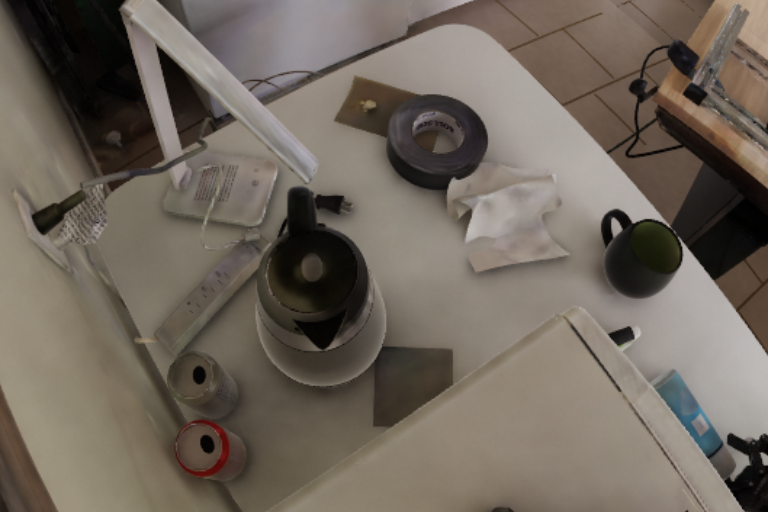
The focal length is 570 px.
[INFO] width across the black tape roll: 15.5 cm
[INFO] farther object (the black mug located at (639,251) | the white desk lamp located at (148,21)): the black mug
[INFO] the black tape roll z distance from camera: 85.2 cm
[INFO] Euclidean the white desk lamp located at (148,21)–the black tape roll located at (440,113): 48.5 cm
